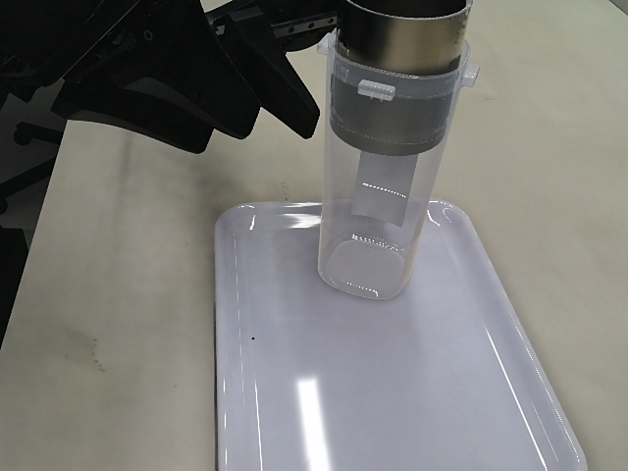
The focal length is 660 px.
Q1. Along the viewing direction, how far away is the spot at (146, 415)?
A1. About 14.7 inches

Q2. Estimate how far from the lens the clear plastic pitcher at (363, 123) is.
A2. About 14.3 inches

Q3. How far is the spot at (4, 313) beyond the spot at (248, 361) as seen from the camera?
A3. About 15.8 inches

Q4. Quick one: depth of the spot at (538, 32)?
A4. About 32.8 inches

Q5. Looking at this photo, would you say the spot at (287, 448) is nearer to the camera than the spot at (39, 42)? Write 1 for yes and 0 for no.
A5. 0

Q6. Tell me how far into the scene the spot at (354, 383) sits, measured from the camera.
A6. About 15.6 inches

